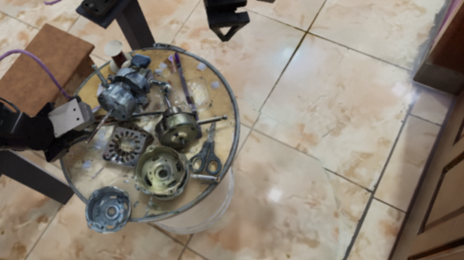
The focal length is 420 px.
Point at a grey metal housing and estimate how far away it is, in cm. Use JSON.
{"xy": [98, 216], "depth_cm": 81.0}
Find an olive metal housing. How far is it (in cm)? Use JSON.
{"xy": [151, 167], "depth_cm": 80.0}
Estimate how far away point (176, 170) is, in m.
0.794
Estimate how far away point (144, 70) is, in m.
0.894
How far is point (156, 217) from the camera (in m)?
0.789
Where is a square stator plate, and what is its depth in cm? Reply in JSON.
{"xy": [113, 155], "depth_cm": 84.2}
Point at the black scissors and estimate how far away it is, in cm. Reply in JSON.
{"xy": [209, 141], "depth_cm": 83.2}
